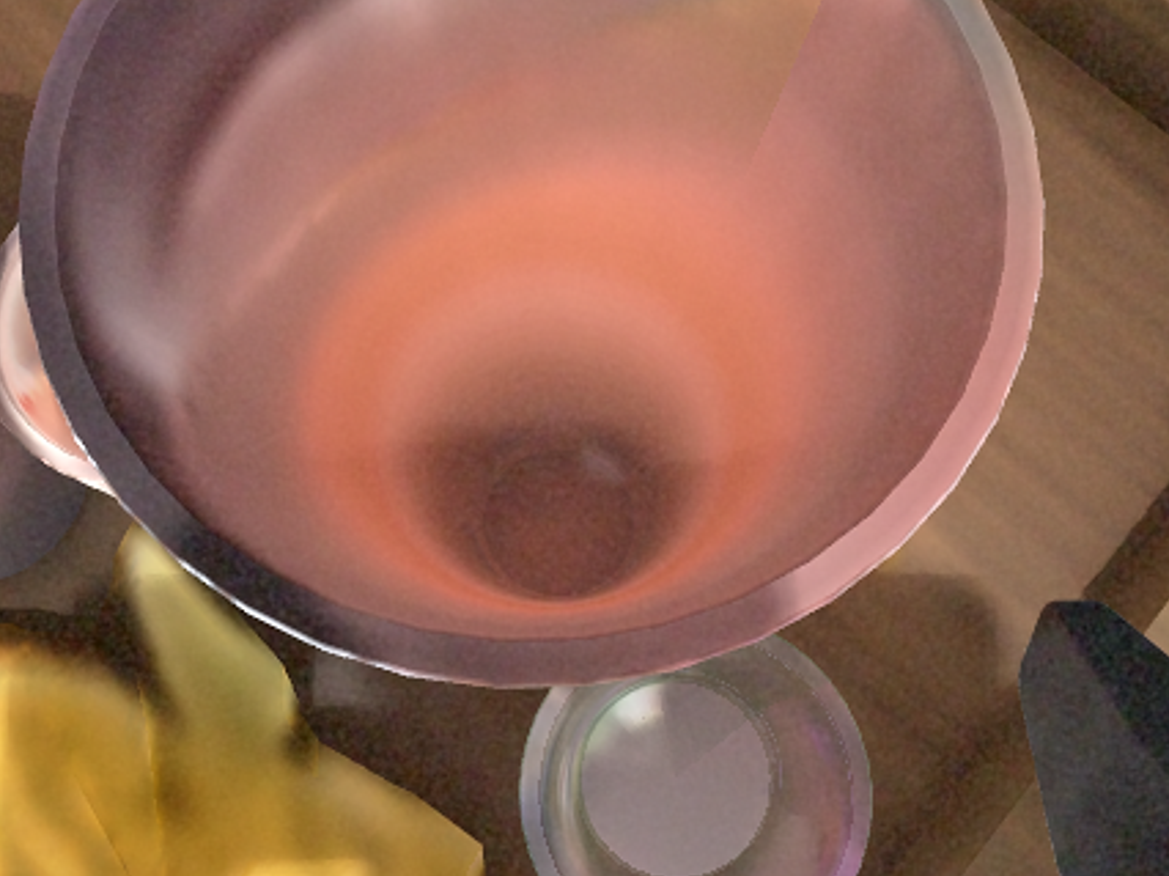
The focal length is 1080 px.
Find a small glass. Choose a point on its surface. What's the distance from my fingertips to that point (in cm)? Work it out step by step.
Where the fingertips would meet: at (502, 644), depth ~ 8.9 cm
Small glass: at (681, 866), depth ~ 23.2 cm
Forward = object depth - fingertip depth = 23.2 - 8.9 = 14.3 cm
Right of the fingertips ~ 2.7 cm
Down from the fingertips ~ 7.1 cm
Straight-line distance = sqrt(forward**2 + right**2 + down**2) = sqrt(14.3**2 + 2.7**2 + 7.1**2) = 16.2 cm
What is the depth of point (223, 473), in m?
0.104
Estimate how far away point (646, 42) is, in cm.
13.0
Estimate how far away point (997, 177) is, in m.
0.094
